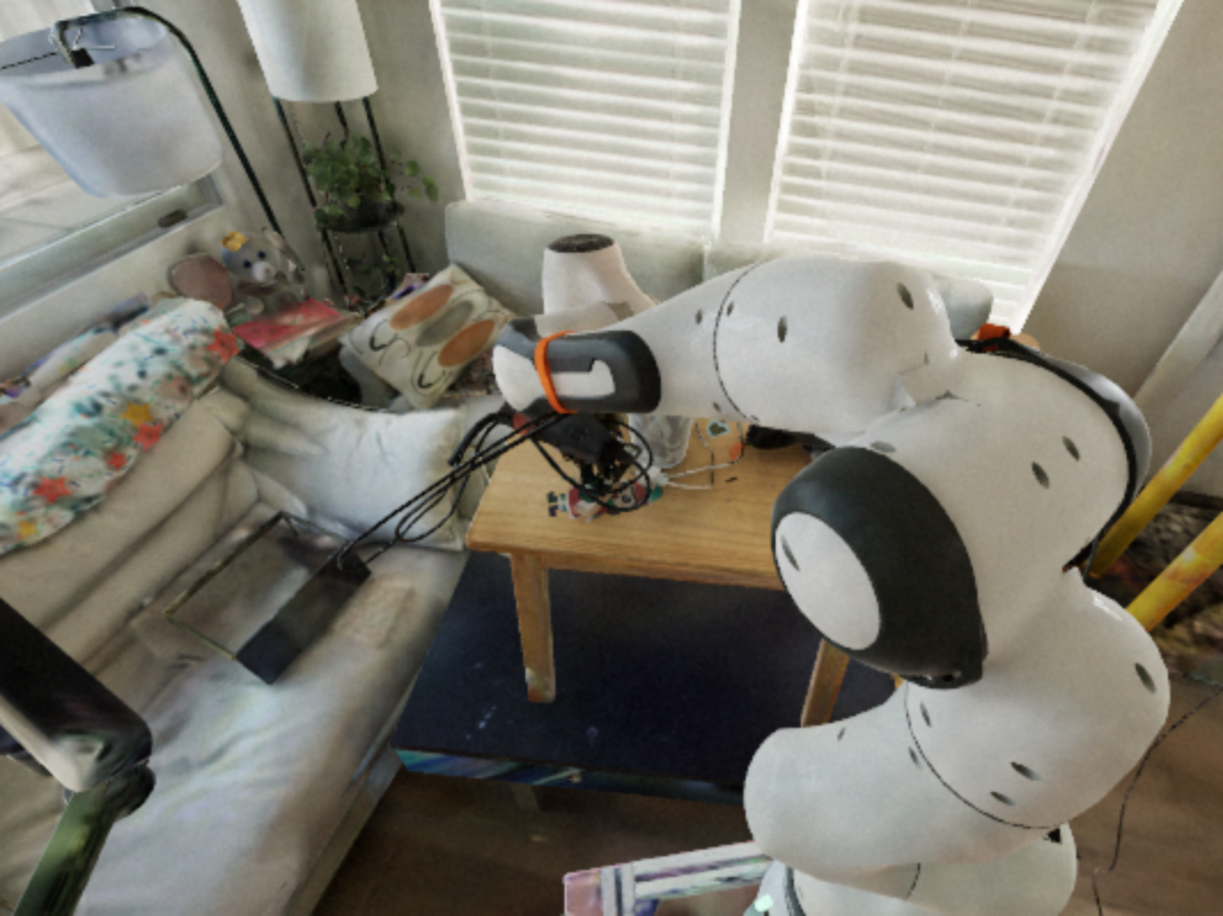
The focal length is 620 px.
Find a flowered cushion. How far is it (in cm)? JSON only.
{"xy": [118, 402], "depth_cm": 130.0}
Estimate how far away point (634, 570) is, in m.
0.88
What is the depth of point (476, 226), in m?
1.93
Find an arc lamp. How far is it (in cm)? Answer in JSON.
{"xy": [67, 97], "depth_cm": 123.1}
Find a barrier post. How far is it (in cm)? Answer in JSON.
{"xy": [1214, 540], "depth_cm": 124.8}
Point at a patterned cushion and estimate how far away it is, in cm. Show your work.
Location: (423, 363)
Endpoints: (399, 301), (467, 369)
Apparent size = sqrt((467 - 399)^2 + (369 - 301)^2) = 96 px
Actual size ≈ 28.5 cm
Distance from the camera = focal length * actual size / apparent size = 620 * 28.5 / 96 = 184.1 cm
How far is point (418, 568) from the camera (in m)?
1.50
